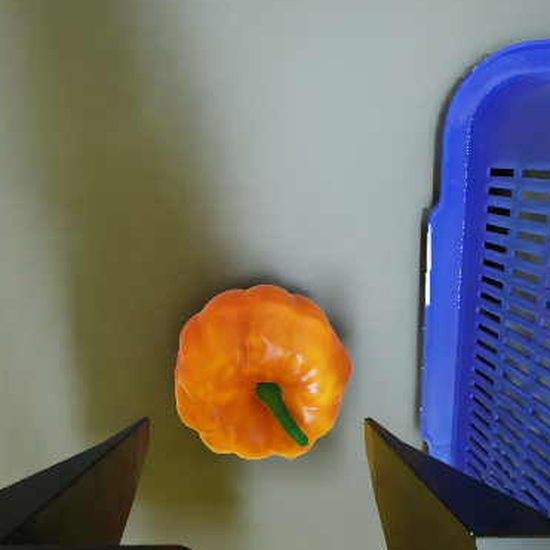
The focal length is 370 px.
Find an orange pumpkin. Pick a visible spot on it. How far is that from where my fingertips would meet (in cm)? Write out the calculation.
Where the fingertips would meet: pixel (257, 453), depth: about 14.9 cm
Orange pumpkin: pixel (269, 340), depth: about 14.9 cm
Forward = object depth - fingertip depth = 14.9 - 14.9 = 0.0 cm
Right of the fingertips: about 0.5 cm
Down from the fingertips: about -4.6 cm
Straight-line distance = sqrt(forward^2 + right^2 + down^2) = sqrt(0.0^2 + 0.5^2 + (-4.6)^2) = 4.6 cm
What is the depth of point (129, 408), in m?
0.204
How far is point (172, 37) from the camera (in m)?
0.158
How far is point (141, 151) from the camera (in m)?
0.170
